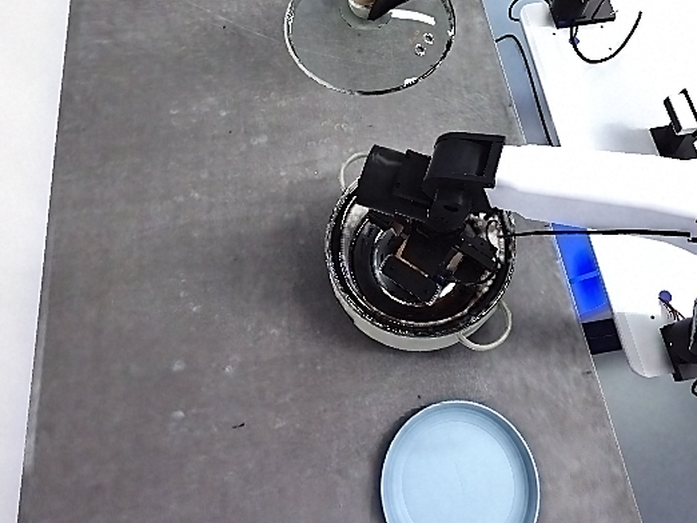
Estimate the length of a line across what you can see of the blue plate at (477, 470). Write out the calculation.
True size ≈ 19.8 cm
Edges: (380, 490), (539, 490)
Size in the image = 539 − 380 = 159 px
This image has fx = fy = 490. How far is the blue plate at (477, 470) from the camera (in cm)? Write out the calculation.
Depth = focal length × true size / size in the image = 490 × 19.8 / 159 = 61.0 cm
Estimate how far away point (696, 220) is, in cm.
32.8
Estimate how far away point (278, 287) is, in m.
0.72
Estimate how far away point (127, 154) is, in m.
0.80
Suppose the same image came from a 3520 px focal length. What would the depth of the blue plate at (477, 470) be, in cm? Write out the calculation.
Depth = focal length × true size / size in the image = 3520 × 19.8 / 159 = 438.3 cm
